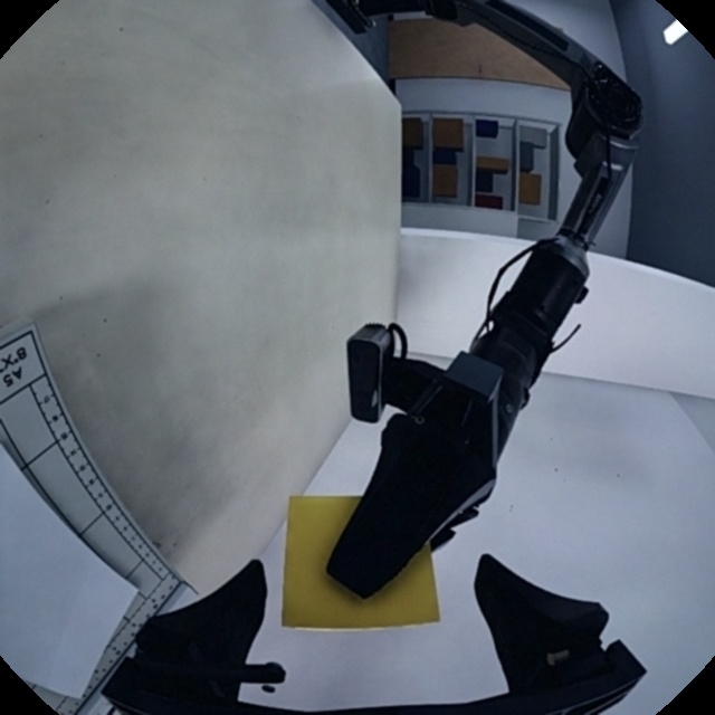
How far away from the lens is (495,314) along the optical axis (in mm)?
241

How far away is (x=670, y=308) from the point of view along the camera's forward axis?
58.3 cm

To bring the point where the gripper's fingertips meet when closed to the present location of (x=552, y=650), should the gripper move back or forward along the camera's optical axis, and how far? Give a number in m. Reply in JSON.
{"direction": "back", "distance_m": 0.068}

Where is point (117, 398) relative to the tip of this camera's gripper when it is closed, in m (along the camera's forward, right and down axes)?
(0.037, -0.156, -0.078)

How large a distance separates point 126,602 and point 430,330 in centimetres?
86.4

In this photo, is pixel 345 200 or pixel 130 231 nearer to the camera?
pixel 130 231

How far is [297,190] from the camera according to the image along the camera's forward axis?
0.317m

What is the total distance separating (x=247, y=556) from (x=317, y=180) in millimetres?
465

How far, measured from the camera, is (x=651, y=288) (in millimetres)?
592

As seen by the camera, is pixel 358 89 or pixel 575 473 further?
pixel 575 473

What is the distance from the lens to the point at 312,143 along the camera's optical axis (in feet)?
1.053

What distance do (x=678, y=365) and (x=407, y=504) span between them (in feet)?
3.516

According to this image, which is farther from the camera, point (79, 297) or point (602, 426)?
point (602, 426)

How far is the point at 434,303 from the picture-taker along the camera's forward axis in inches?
33.22

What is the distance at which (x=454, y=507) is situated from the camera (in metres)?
0.112

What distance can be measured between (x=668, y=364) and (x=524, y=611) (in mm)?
1037

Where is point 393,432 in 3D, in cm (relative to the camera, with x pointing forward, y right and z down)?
(13.5, 1.6, 3.2)

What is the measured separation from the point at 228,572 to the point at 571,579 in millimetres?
423

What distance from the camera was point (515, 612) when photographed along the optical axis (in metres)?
0.080

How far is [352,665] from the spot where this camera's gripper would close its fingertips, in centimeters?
23.1

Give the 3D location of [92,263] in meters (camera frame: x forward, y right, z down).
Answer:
(0.130, -0.147, -0.052)

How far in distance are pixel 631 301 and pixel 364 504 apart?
0.918 m

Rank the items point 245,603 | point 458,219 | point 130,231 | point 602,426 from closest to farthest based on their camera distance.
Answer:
point 245,603, point 130,231, point 602,426, point 458,219

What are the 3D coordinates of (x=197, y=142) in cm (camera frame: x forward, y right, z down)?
(17.6, -11.6, -15.6)

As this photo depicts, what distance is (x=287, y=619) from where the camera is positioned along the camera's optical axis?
0.091 metres

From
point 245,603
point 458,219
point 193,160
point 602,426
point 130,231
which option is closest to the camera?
point 245,603

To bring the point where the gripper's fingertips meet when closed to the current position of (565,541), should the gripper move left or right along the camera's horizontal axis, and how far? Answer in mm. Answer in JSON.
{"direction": "right", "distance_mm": 289}
